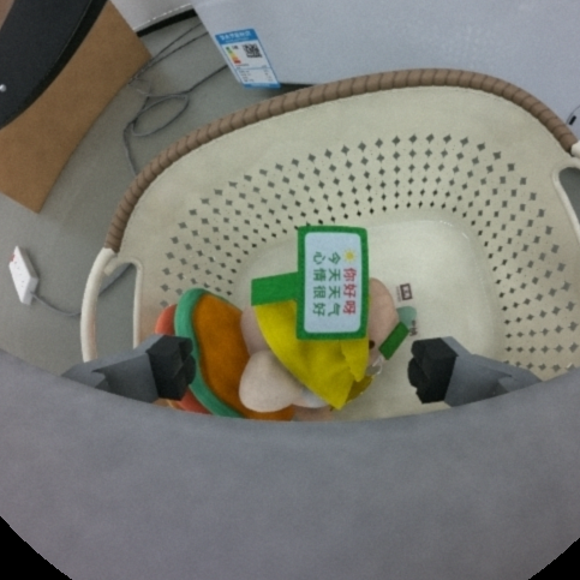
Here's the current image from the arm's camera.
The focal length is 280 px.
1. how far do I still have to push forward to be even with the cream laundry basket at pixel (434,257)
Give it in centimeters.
15.0
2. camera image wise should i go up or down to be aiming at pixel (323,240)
up
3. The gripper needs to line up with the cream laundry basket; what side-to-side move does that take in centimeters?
12.3 right
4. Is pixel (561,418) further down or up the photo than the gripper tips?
down
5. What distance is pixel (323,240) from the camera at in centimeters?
12.7
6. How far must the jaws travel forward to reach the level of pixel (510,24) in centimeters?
6.7
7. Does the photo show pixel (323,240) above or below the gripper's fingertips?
above
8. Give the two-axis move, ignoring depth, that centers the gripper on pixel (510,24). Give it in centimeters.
17.2 right and 21.7 up
